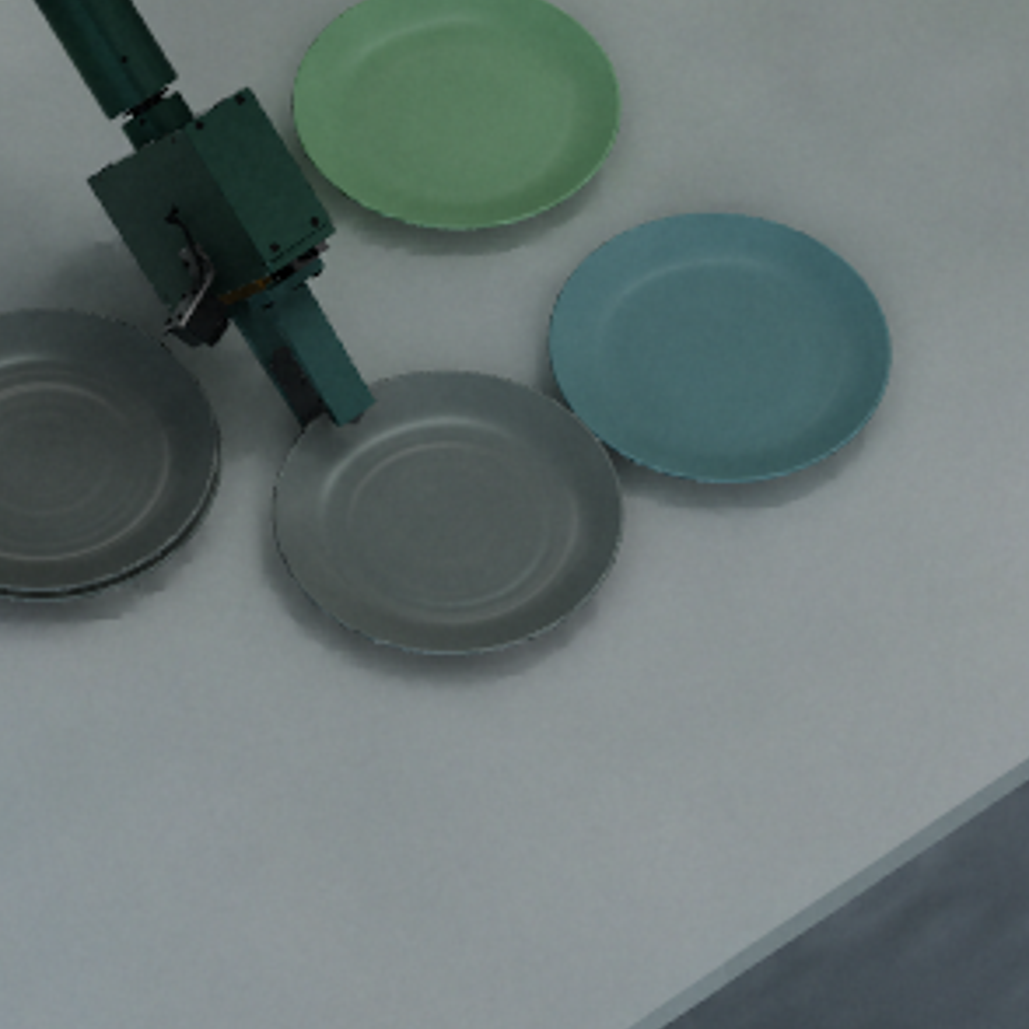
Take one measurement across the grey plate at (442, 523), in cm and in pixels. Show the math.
True size ≈ 18.1 cm
Opposite edges: (273, 512), (623, 512)
Apparent size = 623 − 273 = 350 px
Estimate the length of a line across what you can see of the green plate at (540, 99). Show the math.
True size ≈ 18.5 cm
Opposite edges: (290, 105), (623, 105)
Apparent size = 623 − 290 = 333 px
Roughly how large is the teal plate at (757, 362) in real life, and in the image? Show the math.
True size ≈ 18.3 cm
Opposite edges: (549, 348), (891, 348)
Apparent size = 891 − 549 = 342 px
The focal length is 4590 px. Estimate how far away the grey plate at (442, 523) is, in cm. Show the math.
Depth = focal length × true size / apparent size = 4590 × 18.1 / 350 = 237.4 cm
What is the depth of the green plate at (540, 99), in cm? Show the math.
Depth = focal length × true size / apparent size = 4590 × 18.5 / 333 = 255.0 cm
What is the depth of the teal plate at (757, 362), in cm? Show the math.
Depth = focal length × true size / apparent size = 4590 × 18.3 / 342 = 245.6 cm
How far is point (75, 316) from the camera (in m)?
2.455
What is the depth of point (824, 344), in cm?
246.7
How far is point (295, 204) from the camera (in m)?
2.341
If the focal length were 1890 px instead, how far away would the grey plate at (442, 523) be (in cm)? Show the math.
Depth = focal length × true size / apparent size = 1890 × 18.1 / 350 = 97.7 cm
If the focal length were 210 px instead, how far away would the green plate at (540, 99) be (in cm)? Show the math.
Depth = focal length × true size / apparent size = 210 × 18.5 / 333 = 11.7 cm
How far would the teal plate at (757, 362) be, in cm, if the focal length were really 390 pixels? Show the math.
Depth = focal length × true size / apparent size = 390 × 18.3 / 342 = 20.9 cm
